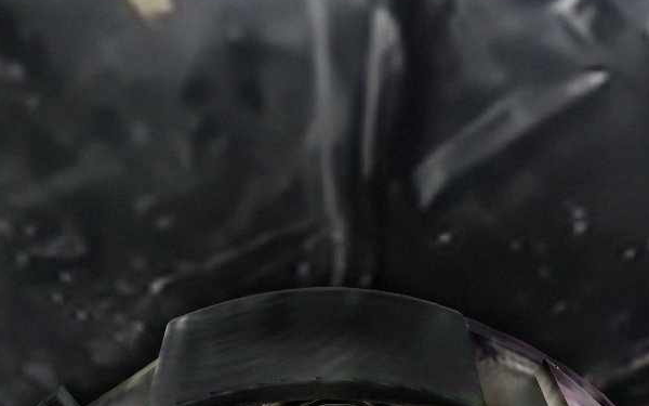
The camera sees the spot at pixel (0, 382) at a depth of 120mm.
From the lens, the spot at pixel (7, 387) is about 120mm away.
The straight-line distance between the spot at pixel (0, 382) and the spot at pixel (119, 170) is 35mm.
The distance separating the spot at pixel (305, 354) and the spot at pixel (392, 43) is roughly 36mm.
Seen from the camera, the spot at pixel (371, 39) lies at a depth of 102mm.
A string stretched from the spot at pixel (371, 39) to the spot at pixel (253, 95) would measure 15mm.
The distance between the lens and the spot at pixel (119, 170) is 108mm.
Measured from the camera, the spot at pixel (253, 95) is 105mm away.
